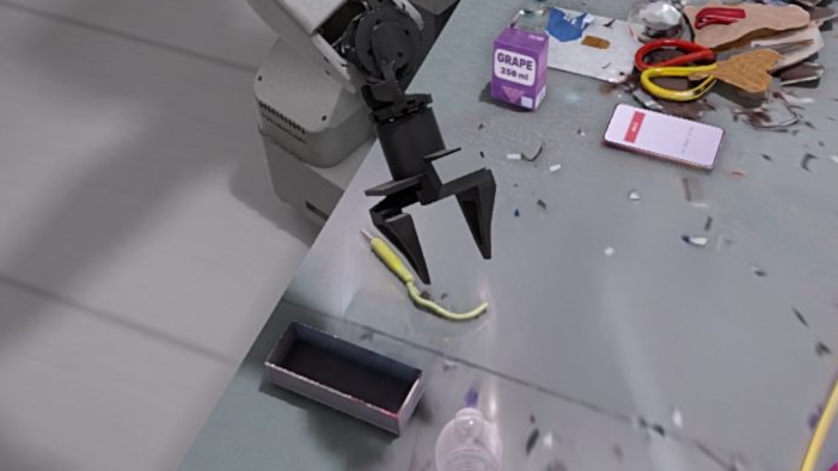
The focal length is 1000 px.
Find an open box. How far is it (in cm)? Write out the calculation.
Location: (337, 384)
Edges: (273, 347), (415, 404)
Span in pixels = √((415 - 273)² + (404 - 347)²) = 153 px
True span ≈ 17.7 cm
Distance from the camera = focal length · true span / span in pixels = 1000 · 17.7 / 153 = 115.7 cm
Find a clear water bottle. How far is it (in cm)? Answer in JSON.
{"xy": [458, 463], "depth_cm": 90.2}
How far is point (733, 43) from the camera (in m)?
1.446
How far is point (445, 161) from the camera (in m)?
0.838
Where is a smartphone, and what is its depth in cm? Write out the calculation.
Location: (680, 151)
Edges: (606, 123), (719, 151)
Span in pixels = √((719 - 606)² + (151 - 123)²) = 116 px
True span ≈ 15.4 cm
Distance from the camera = focal length · true span / span in pixels = 1000 · 15.4 / 116 = 132.8 cm
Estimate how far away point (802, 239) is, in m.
1.245
